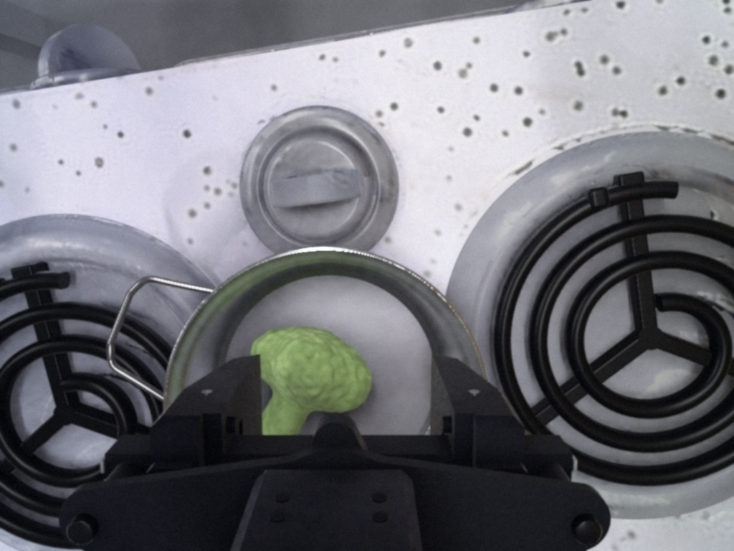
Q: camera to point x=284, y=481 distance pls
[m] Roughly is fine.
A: 0.11
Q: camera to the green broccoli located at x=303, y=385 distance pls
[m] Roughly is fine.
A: 0.19
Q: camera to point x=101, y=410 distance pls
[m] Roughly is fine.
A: 0.24
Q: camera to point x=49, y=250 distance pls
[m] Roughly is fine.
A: 0.23
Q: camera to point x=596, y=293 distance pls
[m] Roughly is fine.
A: 0.21
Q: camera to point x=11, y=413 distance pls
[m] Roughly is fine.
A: 0.24
